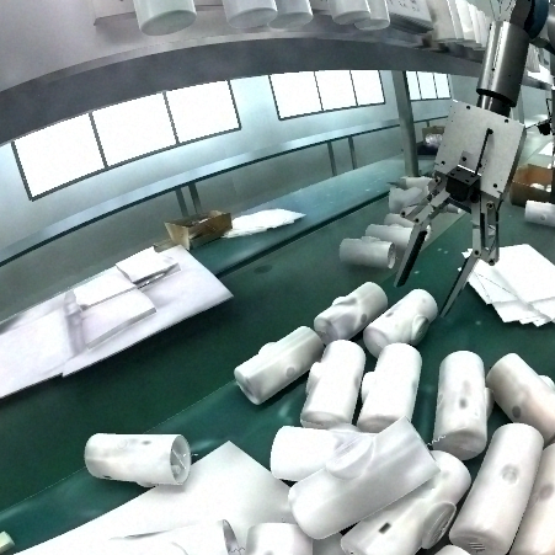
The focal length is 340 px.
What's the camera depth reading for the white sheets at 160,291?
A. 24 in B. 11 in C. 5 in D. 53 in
A

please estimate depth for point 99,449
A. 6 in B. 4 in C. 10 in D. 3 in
C

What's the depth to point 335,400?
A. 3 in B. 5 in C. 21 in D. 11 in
D

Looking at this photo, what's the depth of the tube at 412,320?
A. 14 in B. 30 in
A

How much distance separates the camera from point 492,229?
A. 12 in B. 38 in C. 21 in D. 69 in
A

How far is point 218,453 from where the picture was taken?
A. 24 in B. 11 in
B

